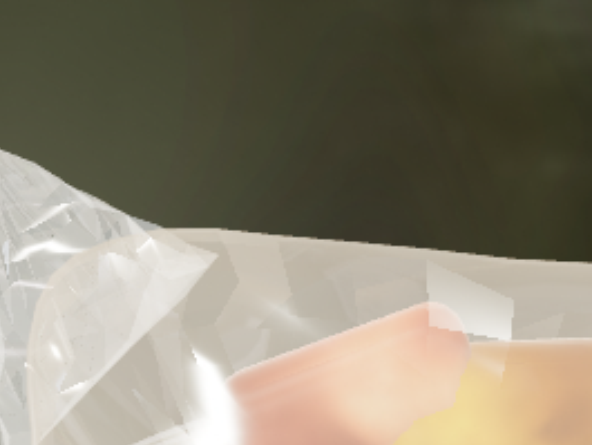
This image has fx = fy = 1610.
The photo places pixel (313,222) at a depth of 363 mm.
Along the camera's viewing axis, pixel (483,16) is 393 mm out.
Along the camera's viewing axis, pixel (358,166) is 370 mm out.
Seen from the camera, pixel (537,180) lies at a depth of 366 mm.
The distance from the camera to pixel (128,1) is 402 mm.
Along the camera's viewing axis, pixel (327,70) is 386 mm out.
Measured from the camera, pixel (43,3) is 403 mm away.
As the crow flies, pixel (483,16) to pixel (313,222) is 71 mm.
